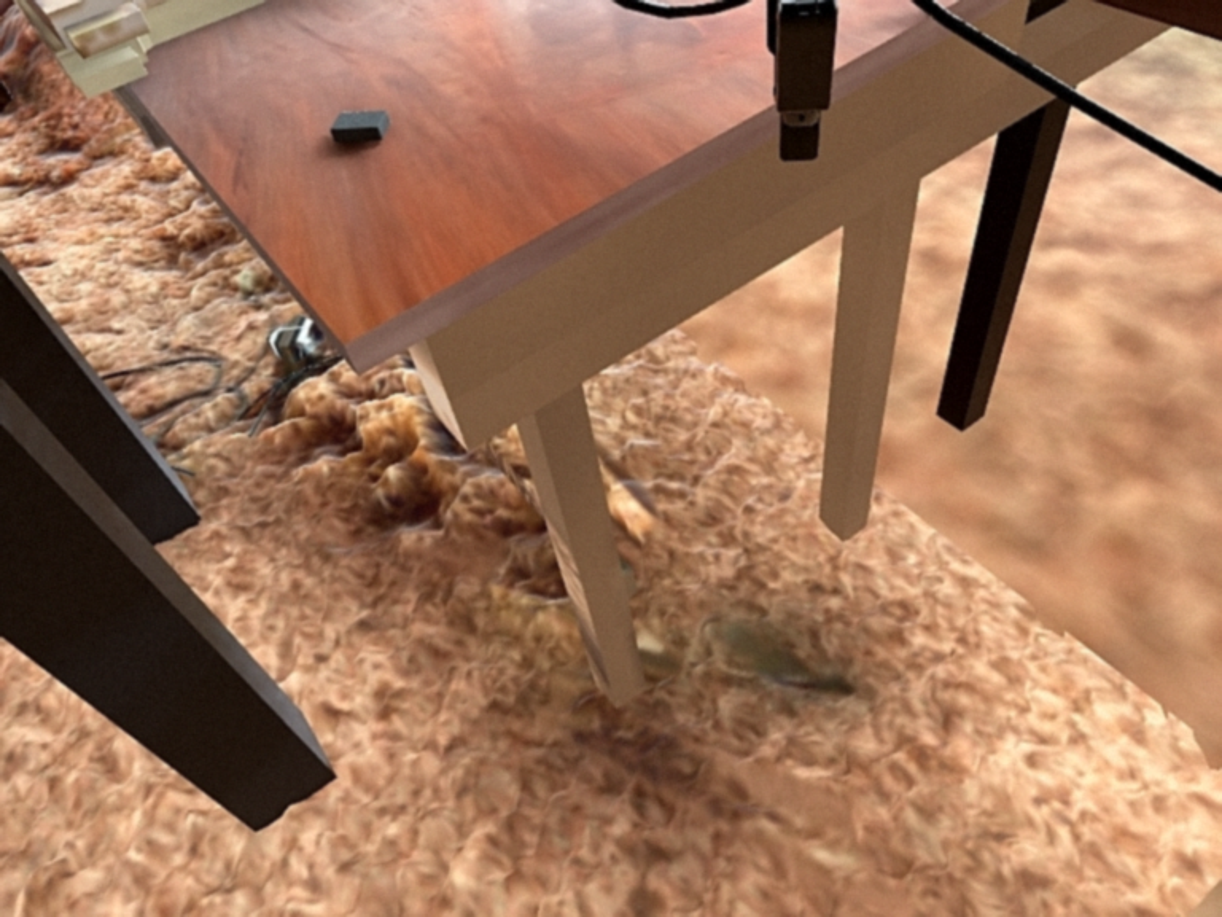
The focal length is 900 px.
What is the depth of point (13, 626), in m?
0.88
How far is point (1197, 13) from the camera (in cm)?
90.3
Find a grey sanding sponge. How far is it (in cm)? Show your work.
Location: (360, 131)
Endpoints: (332, 125), (389, 125)
Size in pixels = 389 − 332 = 57 px
True size ≈ 4.5 cm
Depth = focal length × true size / size in pixels = 900 × 4.5 / 57 = 71.1 cm
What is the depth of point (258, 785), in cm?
126.3
